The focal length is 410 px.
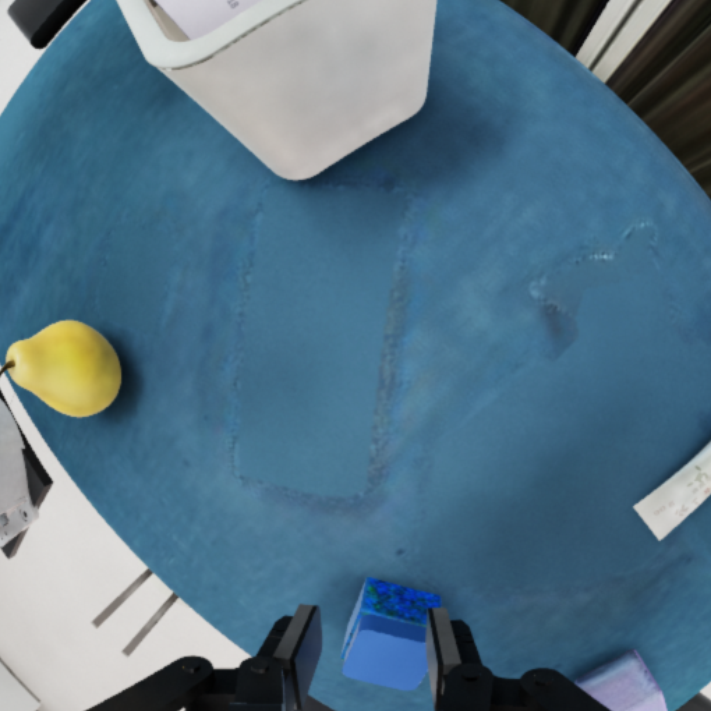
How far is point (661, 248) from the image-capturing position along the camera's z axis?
241mm

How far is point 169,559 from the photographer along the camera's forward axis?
322mm

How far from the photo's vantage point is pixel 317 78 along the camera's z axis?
0.16m

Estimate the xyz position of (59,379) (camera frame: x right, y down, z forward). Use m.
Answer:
(-0.214, 0.017, 0.238)

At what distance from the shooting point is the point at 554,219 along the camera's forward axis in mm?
253

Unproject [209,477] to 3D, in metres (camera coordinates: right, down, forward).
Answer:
(-0.120, 0.098, 0.306)

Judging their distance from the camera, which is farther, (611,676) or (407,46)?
(611,676)

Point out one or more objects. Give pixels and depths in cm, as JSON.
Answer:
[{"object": "blue block", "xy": [396, 662], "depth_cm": 23.4}, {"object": "yellow pear-shaped toy", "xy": [94, 381], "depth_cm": 26.2}, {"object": "white bin", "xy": [335, 63], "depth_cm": 15.6}, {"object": "white floral tube", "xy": [685, 497], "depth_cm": 24.1}]

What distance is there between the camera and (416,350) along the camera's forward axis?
0.902 feet

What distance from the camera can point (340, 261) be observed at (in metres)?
0.28

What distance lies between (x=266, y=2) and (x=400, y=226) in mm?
180

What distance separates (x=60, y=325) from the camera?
9.98 inches

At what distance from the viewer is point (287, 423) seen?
292mm

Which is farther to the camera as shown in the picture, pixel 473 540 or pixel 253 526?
pixel 253 526

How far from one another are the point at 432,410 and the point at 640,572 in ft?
0.83

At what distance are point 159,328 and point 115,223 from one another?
0.11 meters

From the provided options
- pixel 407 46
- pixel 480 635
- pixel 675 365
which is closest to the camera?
pixel 407 46

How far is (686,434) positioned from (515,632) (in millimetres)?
228
